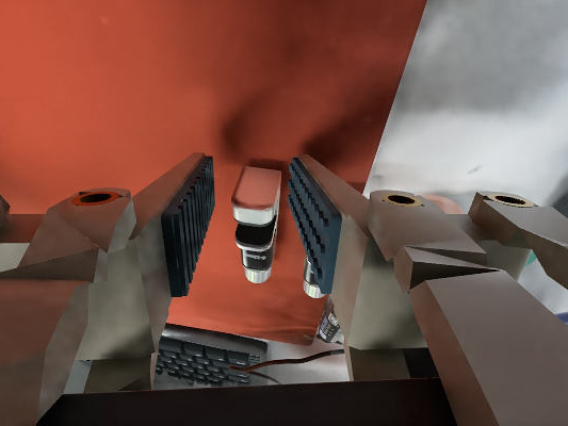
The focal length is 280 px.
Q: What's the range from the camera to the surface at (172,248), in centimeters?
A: 5.2 centimeters.
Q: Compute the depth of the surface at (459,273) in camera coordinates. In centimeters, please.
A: 2.8 centimeters.
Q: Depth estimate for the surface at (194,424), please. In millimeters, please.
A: 17 millimeters.
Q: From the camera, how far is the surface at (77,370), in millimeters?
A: 497 millimeters.
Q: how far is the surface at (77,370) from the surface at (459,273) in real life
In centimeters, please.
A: 68.4 centimeters.
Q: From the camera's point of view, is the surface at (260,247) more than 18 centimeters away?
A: No.
